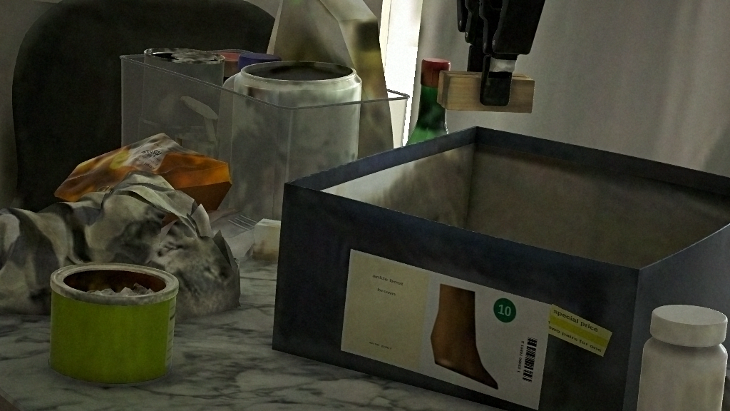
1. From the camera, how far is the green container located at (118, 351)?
About 1.24 m
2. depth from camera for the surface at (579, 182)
About 1.54 m
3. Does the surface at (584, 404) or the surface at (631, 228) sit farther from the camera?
The surface at (631, 228)
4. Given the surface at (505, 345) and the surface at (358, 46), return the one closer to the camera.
The surface at (505, 345)
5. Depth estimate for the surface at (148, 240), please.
About 1.42 m
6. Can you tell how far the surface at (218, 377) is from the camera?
About 1.28 m
